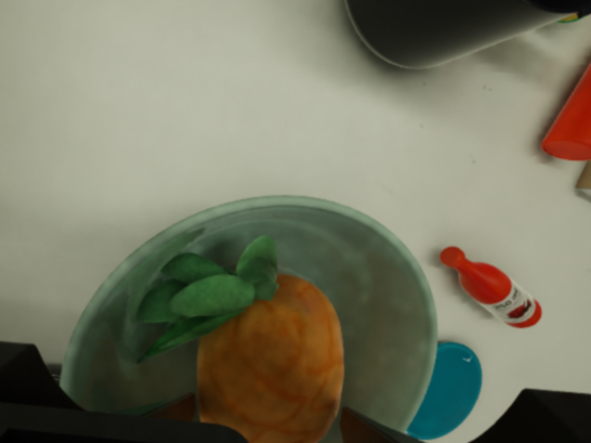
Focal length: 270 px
jaw tips to the red bottle at pixel (522, 312) forward along the gripper's pointing direction (inches) ... 4.1
L/R of the red bottle at pixel (522, 312) w.r.t. gripper ... right
offset from gripper axis to the spot at (328, 139) (inches; use signs: + is left and down) ... -1.4, -5.1
the spot at (51, 295) forward separation from fingertips along the approach axis (inches) ... 1.5
jaw alignment to the spot at (468, 134) (inches; positive means left and down) ... -5.9, -5.2
the spot at (51, 295) horizontal offset from tool tip (inches; use signs: + is left) ... +5.5
forward reach from the gripper tips to the spot at (468, 134) (inches) ... 5.2
